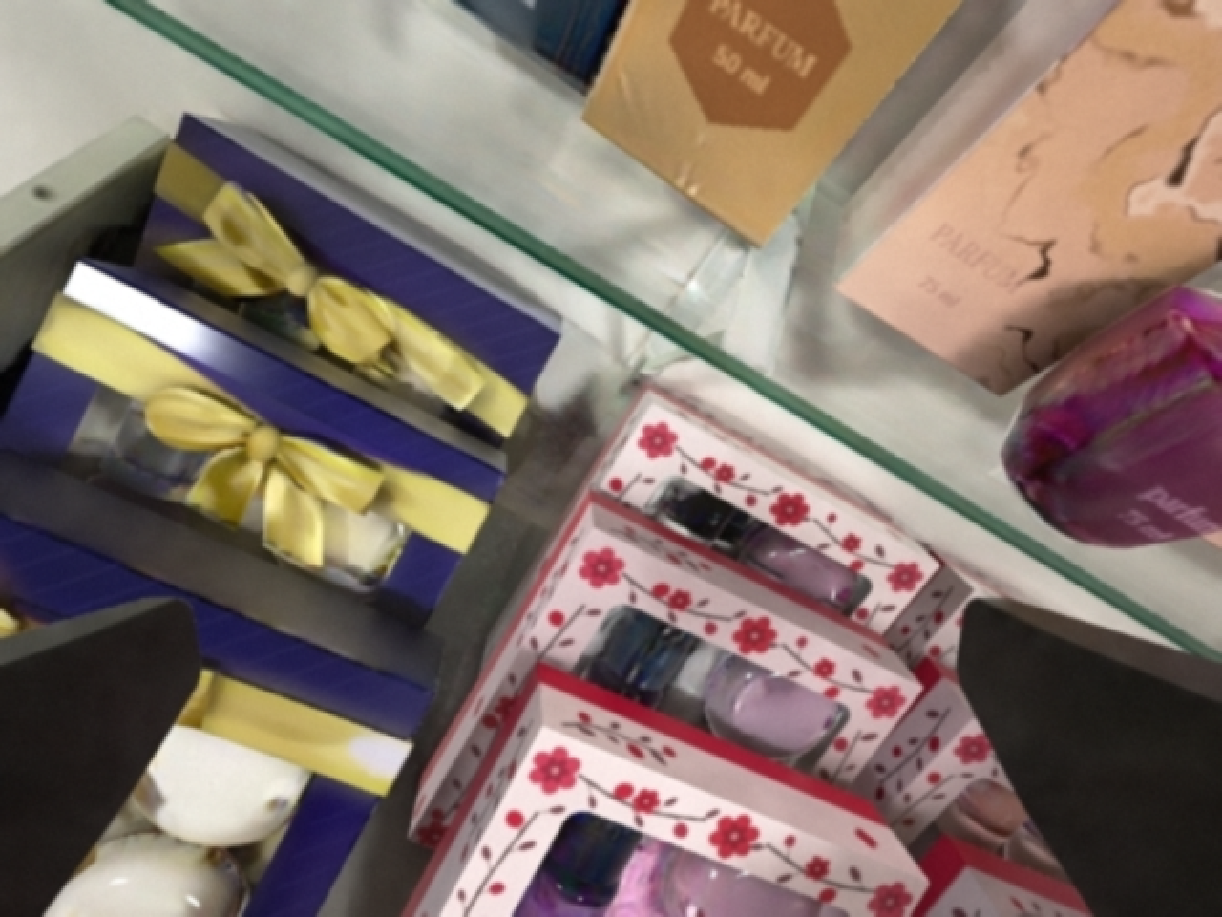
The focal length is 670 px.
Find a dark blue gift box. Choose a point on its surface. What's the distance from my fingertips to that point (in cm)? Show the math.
Where the fingertips would meet: at (579, 644), depth ≈ 7.6 cm
Dark blue gift box: at (386, 532), depth ≈ 25.5 cm
Forward = object depth - fingertip depth = 25.5 - 7.6 = 17.9 cm
Right of the fingertips ≈ -8.2 cm
Down from the fingertips ≈ 0.7 cm
Distance = √(forward² + right² + down²) = √(17.9² + (-8.2)² + 0.7²) = 19.7 cm
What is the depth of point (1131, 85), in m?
0.144
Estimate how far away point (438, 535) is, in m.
0.258
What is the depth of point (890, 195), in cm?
19.4
